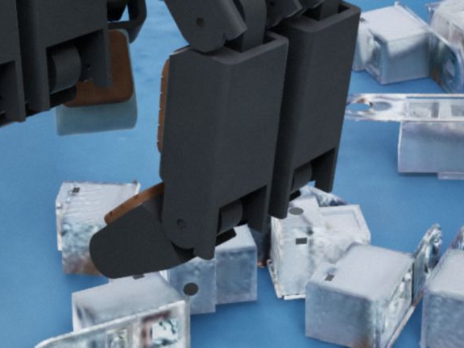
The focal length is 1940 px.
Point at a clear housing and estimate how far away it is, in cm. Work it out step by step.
Pixel: (456, 132)
Edge pixels: (415, 172), (416, 94)
Span in the image = sqrt((416 - 415)**2 + (172 - 94)**2) = 78 px
Physical span ~ 2.4 cm
Distance = focal length * physical span / span in the image = 1940 * 2.4 / 78 = 59.7 cm
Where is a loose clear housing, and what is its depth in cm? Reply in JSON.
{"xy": [408, 55], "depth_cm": 63.4}
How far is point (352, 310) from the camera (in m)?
0.491
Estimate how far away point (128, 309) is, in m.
0.483
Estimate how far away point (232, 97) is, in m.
0.395
